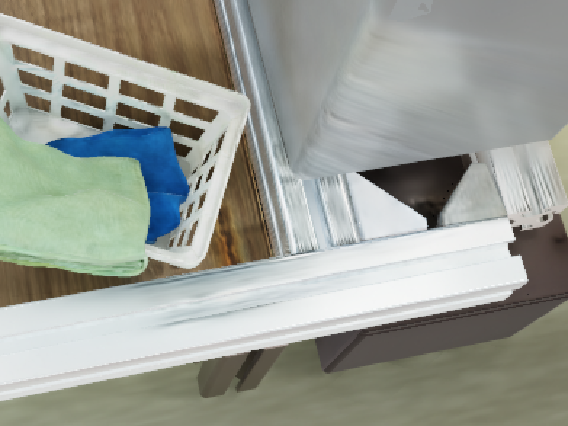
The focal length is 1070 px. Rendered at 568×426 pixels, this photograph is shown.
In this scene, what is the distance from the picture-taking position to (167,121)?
589 mm

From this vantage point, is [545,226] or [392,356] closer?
[545,226]

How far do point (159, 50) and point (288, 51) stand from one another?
0.121m

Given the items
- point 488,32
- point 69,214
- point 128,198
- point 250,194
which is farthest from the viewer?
point 250,194

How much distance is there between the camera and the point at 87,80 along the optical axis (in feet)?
2.044

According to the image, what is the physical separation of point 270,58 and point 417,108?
0.101 metres

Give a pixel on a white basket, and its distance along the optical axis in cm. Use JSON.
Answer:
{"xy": [180, 86], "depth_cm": 57.0}

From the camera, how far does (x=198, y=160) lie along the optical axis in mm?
604

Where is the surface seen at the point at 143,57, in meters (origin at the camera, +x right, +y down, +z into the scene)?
(-0.083, -0.092, 0.634)

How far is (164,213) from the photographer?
579 millimetres

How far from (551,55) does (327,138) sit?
0.112 m

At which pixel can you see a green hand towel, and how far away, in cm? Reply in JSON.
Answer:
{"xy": [74, 210], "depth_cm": 52.1}

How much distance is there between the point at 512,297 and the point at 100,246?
250 mm

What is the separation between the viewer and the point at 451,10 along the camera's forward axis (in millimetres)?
427

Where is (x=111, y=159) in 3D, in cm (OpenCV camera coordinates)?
(-9.4, -2.9, 58.2)

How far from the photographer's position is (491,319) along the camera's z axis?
66.0 cm

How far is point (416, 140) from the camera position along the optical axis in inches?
22.11

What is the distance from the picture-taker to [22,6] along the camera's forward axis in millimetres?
632

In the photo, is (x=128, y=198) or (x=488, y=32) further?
(x=128, y=198)
